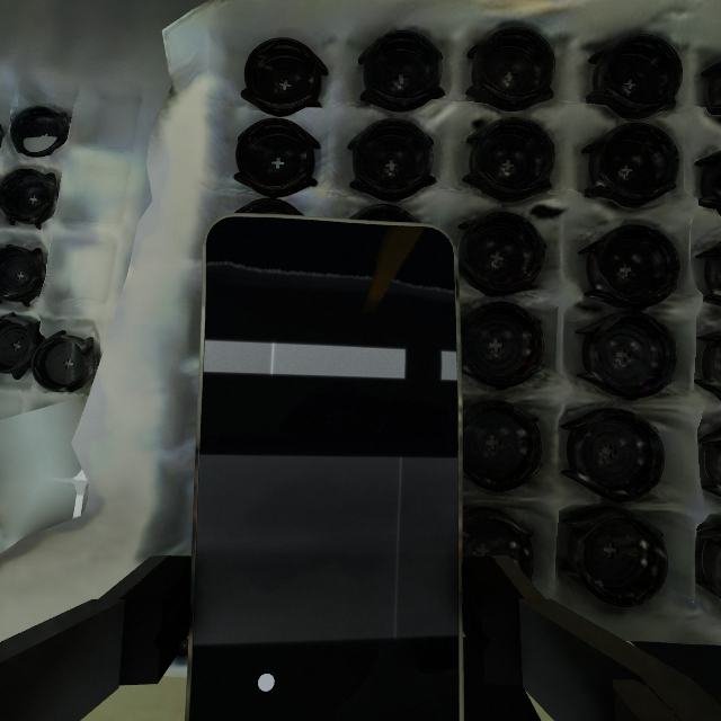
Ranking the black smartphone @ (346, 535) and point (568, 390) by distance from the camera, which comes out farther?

point (568, 390)

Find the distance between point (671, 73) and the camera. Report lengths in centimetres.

14.7 cm

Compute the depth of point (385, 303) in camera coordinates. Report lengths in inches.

2.8 in

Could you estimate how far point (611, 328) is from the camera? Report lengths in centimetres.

14.2 cm

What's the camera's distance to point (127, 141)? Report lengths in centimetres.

22.7 cm

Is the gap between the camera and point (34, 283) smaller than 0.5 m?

yes

